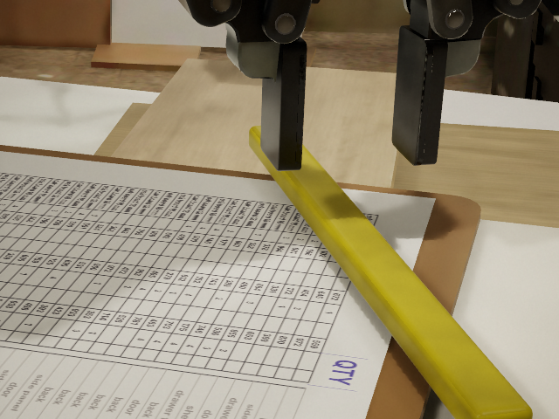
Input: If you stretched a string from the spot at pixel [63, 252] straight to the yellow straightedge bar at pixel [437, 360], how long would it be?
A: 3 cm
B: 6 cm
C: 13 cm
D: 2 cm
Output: C
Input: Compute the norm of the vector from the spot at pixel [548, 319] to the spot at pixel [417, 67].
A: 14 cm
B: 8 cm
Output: B
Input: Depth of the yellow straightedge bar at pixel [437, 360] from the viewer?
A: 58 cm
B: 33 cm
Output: B
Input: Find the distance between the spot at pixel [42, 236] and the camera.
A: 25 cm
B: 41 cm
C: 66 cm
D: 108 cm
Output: B
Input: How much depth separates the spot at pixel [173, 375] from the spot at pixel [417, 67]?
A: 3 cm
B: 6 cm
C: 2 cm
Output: B
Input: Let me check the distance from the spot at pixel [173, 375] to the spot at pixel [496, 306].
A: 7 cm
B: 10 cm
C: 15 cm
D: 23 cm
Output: B
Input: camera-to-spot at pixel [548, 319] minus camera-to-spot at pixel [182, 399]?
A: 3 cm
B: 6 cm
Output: B
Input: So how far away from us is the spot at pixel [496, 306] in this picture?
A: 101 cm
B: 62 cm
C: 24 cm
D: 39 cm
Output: D
